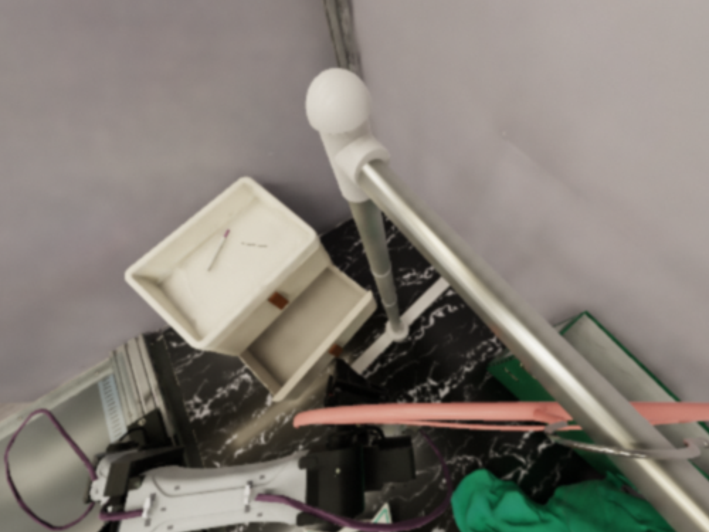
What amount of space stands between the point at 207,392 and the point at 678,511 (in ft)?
2.641

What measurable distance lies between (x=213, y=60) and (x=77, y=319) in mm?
617

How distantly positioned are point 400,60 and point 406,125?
99 millimetres

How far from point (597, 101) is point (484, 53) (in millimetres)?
126

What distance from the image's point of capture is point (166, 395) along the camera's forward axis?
73.3cm

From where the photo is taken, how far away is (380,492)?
529 mm

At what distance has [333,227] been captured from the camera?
872mm

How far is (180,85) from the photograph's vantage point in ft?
1.491

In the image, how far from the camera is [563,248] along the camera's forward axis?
0.302 meters

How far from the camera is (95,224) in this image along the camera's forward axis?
1.804ft

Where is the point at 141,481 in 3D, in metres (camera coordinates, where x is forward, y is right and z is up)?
(0.310, -0.216, -0.227)

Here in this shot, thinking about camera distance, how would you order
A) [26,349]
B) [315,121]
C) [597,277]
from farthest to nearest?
1. [26,349]
2. [597,277]
3. [315,121]

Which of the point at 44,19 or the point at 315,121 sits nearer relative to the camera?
the point at 315,121

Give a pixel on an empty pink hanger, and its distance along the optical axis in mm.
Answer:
(559, 423), 113 mm

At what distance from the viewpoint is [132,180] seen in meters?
0.522

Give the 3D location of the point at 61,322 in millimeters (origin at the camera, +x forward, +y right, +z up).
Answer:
(671, -599, -125)

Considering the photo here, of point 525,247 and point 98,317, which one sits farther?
point 98,317

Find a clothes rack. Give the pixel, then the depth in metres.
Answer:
[577, 382], 0.087 metres

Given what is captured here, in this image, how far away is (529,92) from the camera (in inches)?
9.74
